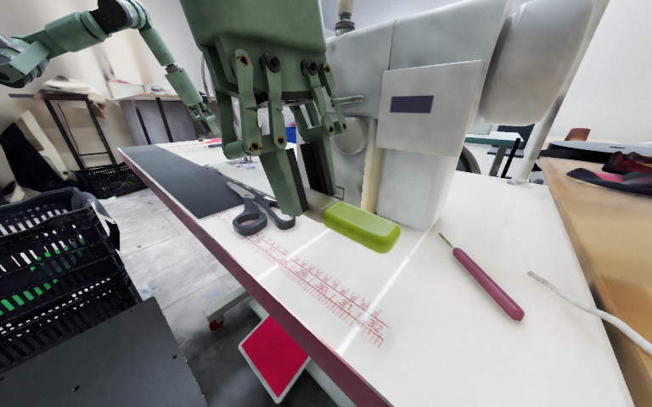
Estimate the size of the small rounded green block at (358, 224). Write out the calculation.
Actual size: about 5.7 cm
Edges: (326, 208), (396, 243)
Apparent size = sqrt((396 - 326)^2 + (243 - 208)^2) = 78 px
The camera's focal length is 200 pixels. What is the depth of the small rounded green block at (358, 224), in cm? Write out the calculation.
Distance from the camera = focal length * actual size / apparent size = 200 * 5.7 / 78 = 14.6 cm
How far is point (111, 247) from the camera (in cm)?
82.3
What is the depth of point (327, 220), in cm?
15.3
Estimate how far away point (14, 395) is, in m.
0.436
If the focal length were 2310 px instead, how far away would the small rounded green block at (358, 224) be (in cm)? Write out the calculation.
Distance from the camera = focal length * actual size / apparent size = 2310 * 5.7 / 78 = 168.8 cm
